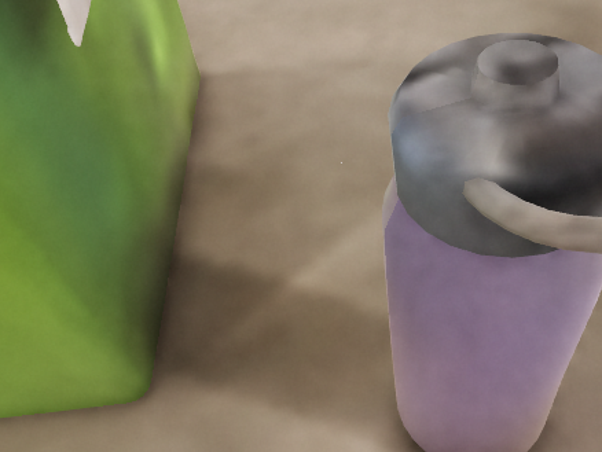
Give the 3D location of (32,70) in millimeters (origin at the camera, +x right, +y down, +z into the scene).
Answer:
(-136, -78, 308)

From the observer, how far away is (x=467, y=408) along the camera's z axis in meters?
0.26

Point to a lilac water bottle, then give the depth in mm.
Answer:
(499, 320), 197 mm

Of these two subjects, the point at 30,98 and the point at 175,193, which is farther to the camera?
the point at 175,193

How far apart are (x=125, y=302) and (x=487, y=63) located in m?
0.28

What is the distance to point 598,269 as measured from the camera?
0.625ft

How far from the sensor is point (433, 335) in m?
0.22

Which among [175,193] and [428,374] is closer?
[428,374]

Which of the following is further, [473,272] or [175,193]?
[175,193]

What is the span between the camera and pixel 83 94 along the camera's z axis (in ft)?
1.18

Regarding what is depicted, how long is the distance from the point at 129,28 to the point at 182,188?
141mm

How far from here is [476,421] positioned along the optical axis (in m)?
0.27

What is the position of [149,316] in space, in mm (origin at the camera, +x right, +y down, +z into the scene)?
(-106, 65, 413)

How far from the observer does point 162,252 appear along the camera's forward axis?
18.00 inches

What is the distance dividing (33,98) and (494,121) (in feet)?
0.78

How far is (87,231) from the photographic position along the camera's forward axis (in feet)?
1.12

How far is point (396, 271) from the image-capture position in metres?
0.22
